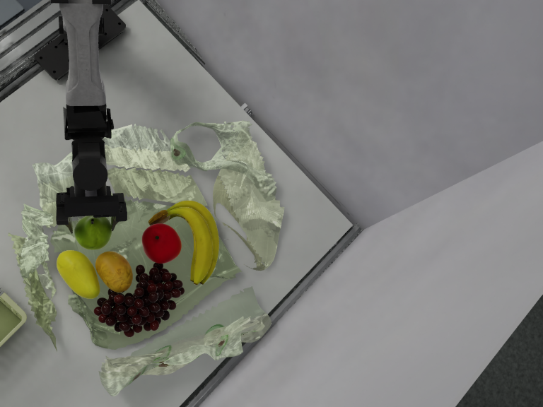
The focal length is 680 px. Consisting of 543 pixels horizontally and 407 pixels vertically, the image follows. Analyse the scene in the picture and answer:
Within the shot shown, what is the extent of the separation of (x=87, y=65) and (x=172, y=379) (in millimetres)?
636

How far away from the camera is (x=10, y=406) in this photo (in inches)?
49.74

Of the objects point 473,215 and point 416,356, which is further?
point 473,215

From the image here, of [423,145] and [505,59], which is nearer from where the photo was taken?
[505,59]

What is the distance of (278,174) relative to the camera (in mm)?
1505

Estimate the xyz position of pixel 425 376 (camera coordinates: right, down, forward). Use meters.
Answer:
(0.134, 0.150, 0.586)

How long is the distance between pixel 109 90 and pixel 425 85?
718 mm

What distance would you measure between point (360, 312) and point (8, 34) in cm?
97.2

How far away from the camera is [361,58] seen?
1.110 metres

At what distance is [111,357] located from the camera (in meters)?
1.328

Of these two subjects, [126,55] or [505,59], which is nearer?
[505,59]

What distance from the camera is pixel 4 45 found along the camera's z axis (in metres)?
1.407

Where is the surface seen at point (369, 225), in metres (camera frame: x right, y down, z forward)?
(0.219, 0.048, 1.511)

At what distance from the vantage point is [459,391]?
51.1cm

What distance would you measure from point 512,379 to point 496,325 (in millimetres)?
1991

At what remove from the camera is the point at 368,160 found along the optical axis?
4.340 ft

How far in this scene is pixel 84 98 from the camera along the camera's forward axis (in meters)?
1.133
